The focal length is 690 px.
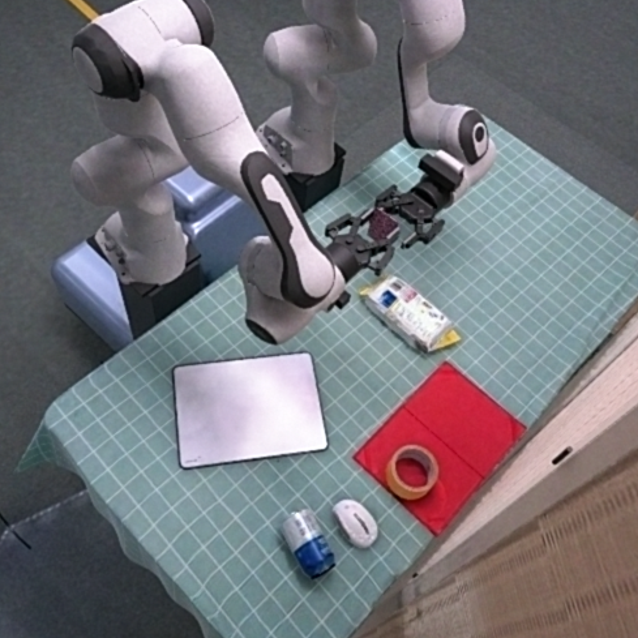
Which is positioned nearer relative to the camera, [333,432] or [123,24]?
[123,24]

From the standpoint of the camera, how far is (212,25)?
3.350ft

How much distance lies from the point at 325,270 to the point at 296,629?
65.4 cm

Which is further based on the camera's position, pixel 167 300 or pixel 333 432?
pixel 167 300

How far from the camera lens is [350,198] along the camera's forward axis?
175.0 cm

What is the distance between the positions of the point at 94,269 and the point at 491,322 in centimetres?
118.7

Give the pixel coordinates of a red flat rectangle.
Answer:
[453,419]

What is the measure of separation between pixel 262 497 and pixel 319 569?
0.18m

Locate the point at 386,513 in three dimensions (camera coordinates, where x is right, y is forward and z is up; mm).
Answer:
(133, 1362, -381)

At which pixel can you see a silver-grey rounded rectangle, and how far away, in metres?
(291, 418), 1.435 metres

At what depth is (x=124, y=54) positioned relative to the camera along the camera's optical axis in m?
0.94

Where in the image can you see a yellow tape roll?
(429, 461)

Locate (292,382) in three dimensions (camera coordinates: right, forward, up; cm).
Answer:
(-5.5, 147.5, -13.6)

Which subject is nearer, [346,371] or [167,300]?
[346,371]

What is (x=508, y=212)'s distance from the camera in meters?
1.78

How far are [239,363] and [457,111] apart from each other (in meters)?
0.69

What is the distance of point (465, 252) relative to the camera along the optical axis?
1703mm

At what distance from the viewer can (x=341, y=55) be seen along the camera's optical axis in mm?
1475

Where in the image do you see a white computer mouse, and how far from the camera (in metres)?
(358, 517), 1.314 metres

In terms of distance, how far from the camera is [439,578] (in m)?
1.08

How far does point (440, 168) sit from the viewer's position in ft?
4.46
